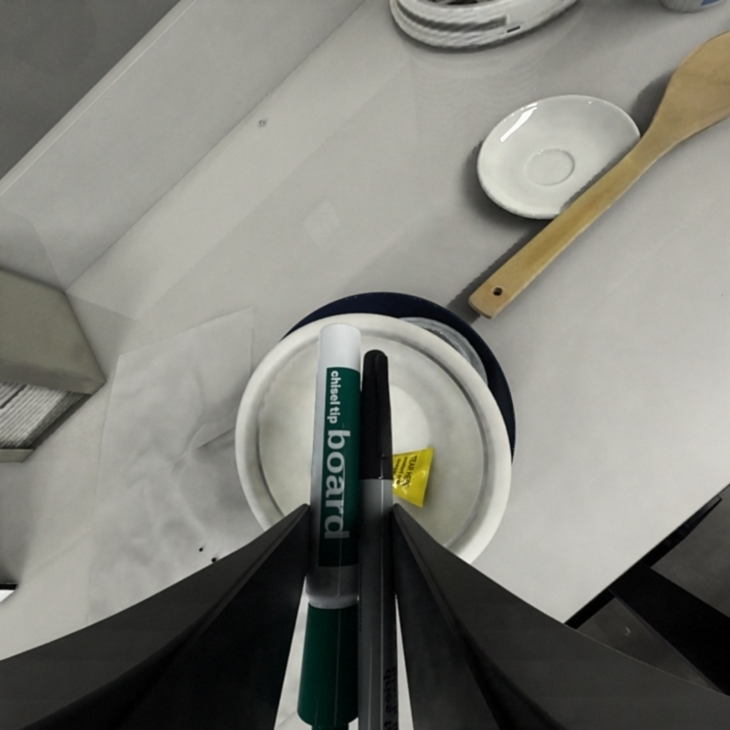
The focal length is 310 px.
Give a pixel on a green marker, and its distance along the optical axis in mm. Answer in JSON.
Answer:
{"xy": [341, 454], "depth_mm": 103}

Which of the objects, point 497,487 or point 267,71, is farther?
point 267,71

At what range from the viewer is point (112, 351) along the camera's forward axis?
366 mm

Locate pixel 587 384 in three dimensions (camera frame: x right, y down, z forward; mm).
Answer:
(166, 15, 232)

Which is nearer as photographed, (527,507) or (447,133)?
(527,507)

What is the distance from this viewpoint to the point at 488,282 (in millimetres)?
243

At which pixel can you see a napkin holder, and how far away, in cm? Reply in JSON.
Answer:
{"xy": [48, 361], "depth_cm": 31.3}

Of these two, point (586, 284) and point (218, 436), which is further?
point (218, 436)

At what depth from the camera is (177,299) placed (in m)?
0.358

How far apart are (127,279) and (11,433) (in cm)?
20.7

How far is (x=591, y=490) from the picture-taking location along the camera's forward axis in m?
0.216

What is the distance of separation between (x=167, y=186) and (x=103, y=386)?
0.264 meters

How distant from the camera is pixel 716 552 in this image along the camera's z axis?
814 mm

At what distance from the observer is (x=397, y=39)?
36.4 cm

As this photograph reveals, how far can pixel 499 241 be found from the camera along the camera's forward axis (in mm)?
275

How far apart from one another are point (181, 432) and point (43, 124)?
341 millimetres

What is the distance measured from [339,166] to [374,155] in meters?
0.040

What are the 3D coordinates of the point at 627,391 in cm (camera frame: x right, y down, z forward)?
(19.0, 1.9, 22.4)

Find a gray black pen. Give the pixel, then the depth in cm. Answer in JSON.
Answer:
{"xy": [381, 709], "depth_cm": 7.7}

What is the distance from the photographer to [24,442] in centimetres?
35.6

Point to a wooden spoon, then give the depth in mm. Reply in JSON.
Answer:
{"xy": [701, 80], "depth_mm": 236}
